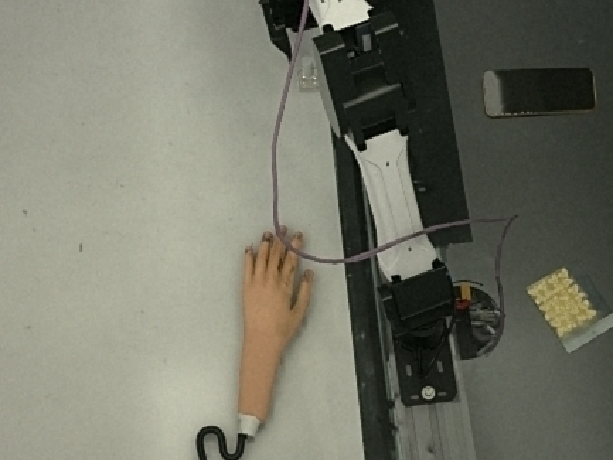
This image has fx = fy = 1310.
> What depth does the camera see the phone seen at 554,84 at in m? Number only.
1.78
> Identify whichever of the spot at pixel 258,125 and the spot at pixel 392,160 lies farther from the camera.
spot at pixel 258,125
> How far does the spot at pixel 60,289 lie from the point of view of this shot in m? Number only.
1.72
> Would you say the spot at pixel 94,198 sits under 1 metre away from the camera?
nope
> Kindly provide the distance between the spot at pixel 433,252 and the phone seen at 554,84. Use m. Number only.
0.39
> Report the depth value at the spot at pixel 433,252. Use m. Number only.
1.53
